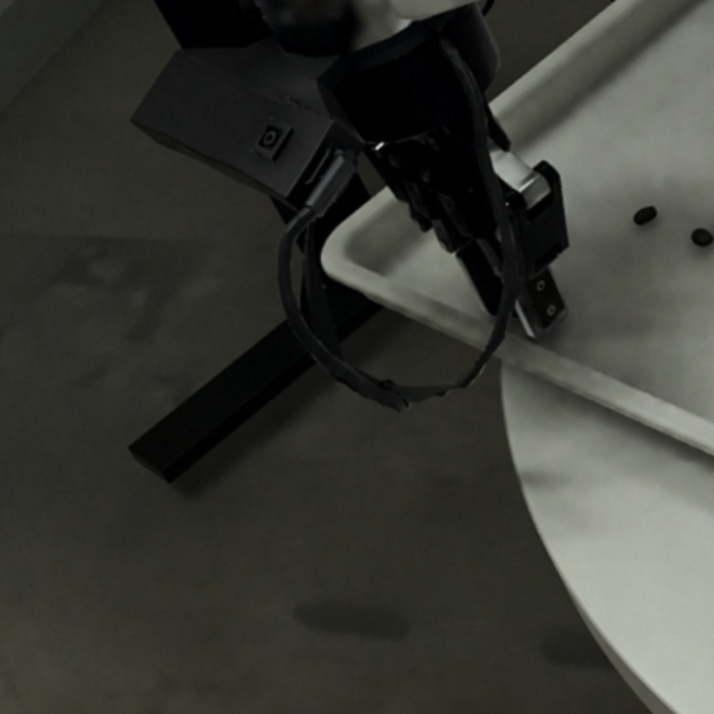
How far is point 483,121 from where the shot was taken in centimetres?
88.1

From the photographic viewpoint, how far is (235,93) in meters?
0.899

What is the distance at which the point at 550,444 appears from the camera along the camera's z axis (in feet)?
3.143

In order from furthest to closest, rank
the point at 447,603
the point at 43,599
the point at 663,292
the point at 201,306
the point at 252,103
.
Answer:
the point at 201,306 → the point at 43,599 → the point at 447,603 → the point at 663,292 → the point at 252,103

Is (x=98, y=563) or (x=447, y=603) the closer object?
(x=447, y=603)

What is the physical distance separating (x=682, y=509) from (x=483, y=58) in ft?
0.663

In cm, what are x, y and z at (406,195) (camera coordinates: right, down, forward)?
(2.2, -7.3, 101.7)

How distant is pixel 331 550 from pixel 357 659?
16.2 centimetres

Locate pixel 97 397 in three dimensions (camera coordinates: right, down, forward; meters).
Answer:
(-0.293, 0.046, 2.525)

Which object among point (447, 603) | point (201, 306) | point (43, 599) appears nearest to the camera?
point (447, 603)

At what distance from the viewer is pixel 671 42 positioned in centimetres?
115.5

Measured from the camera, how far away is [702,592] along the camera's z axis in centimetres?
85.3

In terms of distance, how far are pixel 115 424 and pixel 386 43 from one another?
160.7 centimetres

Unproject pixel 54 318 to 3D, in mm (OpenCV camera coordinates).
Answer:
(-365, -46, 2698)

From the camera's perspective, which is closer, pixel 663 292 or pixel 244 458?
pixel 663 292

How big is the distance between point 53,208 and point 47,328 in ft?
0.915

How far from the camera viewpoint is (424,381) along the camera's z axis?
7.526ft

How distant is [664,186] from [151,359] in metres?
1.531

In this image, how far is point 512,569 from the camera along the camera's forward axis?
2021mm

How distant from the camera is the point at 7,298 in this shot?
2.784m

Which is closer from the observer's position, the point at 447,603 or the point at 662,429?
the point at 662,429

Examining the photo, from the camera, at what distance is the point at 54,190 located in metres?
2.952

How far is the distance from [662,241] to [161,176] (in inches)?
74.09
